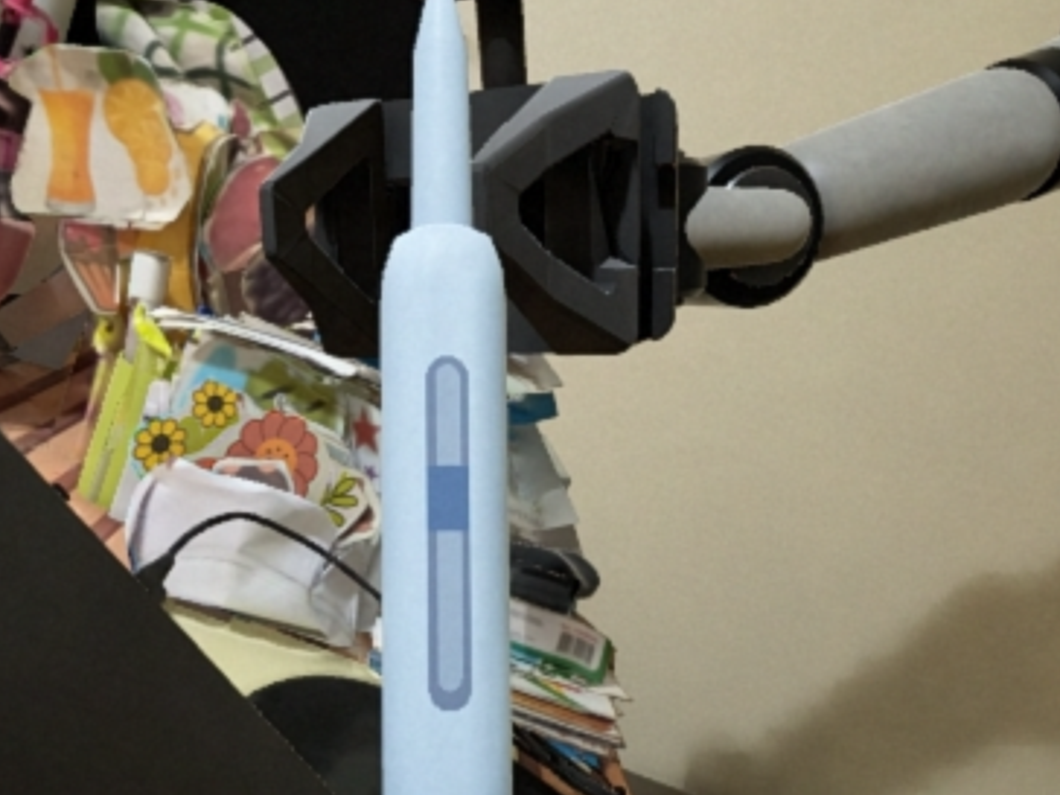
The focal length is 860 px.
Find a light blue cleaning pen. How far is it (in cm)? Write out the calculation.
Location: (426, 770)
Edge pixels: (381, 551), (508, 551)
Size in pixels = 508 − 381 = 127 px
Actual size ≈ 1.2 cm
Depth = focal length × actual size ÷ size in pixels = 860 × 1.2 ÷ 127 = 8.1 cm
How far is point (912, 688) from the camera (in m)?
0.860
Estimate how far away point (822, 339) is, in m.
0.770
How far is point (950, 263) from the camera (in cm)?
75.2
